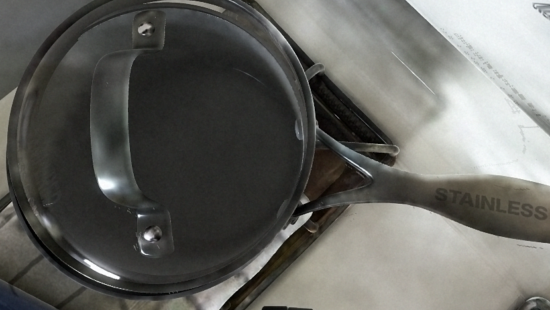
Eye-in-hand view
Measured from the camera, the closer of pixel (329, 229) and the saucepan lid near (163, 128) is the saucepan lid near (163, 128).
Seen from the camera, pixel (504, 297) lies at a depth of 26.5 centimeters.
The estimated depth of pixel (334, 289) from the camera is 28.2 centimeters.
The scene depth at pixel (463, 292) is 26.9 centimeters.
In this image, the depth of pixel (385, 114) is roughly 28.6 centimeters.
From the viewpoint of this photo, pixel (99, 102) is 13.2 centimeters away.
